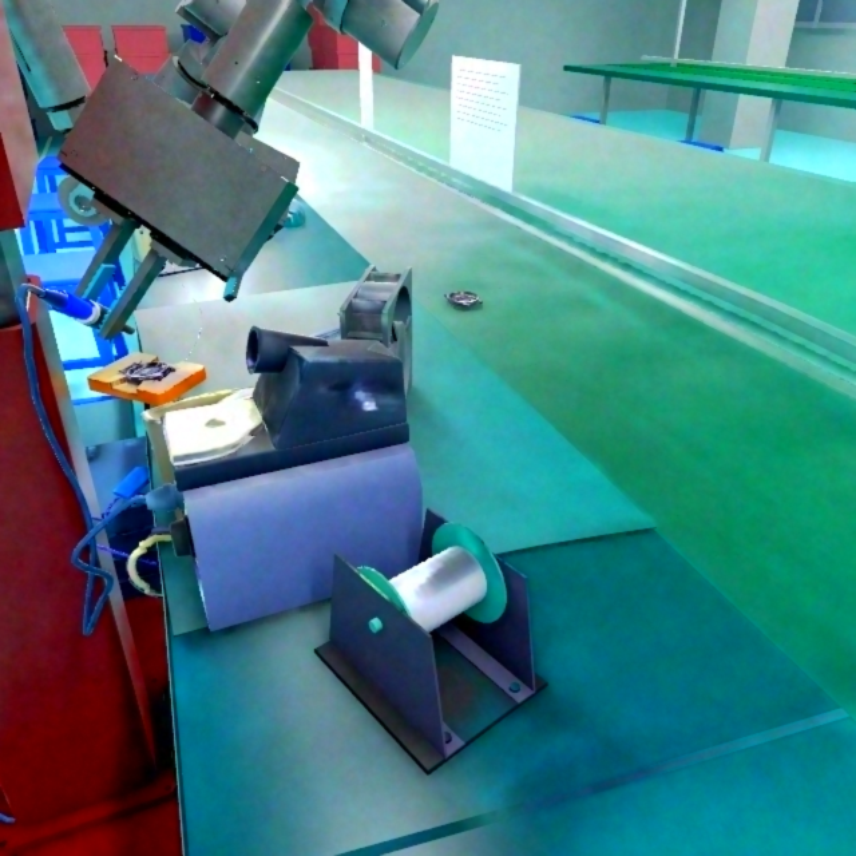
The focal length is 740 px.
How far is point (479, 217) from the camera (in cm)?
141.8
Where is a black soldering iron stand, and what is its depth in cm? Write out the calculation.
Pixel: (363, 412)
Opposite edges: (267, 329), (297, 466)
Size in the image = sqrt((297 - 267)**2 + (466 - 329)**2) = 140 px
Actual size ~ 8.6 cm
Distance = focal length * actual size / size in the image = 740 * 8.6 / 140 = 45.5 cm
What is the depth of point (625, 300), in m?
1.013
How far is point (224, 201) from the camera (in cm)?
52.4
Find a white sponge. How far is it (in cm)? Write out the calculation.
Pixel: (242, 420)
Opposite edges: (167, 440), (263, 424)
Size in the image = sqrt((263 - 167)**2 + (440 - 424)**2) = 97 px
Actual size ~ 5.8 cm
Distance = focal length * actual size / size in the image = 740 * 5.8 / 97 = 44.2 cm
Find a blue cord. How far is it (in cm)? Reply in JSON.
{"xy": [43, 419], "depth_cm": 47.9}
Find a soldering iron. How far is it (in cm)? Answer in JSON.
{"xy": [58, 298], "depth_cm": 47.5}
